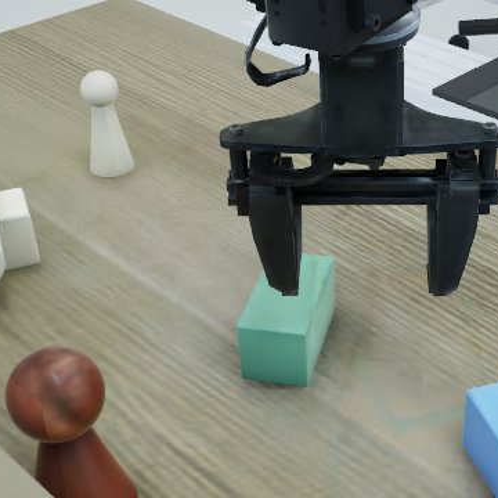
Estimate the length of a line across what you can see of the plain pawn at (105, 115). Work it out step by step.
Real span ≈ 6.1 cm
Edges: (100, 70), (113, 176)
Apparent span = √((113 - 100)² + (176 - 70)²) = 107 px
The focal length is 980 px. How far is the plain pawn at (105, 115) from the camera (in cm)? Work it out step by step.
Distance = focal length × real span / apparent span = 980 × 6.1 / 107 = 55.9 cm
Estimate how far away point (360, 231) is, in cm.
51.6
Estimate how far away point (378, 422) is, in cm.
39.8
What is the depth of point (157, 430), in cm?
39.4
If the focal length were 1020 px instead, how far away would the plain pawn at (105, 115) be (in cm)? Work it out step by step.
Distance = focal length × real span / apparent span = 1020 × 6.1 / 107 = 58.1 cm
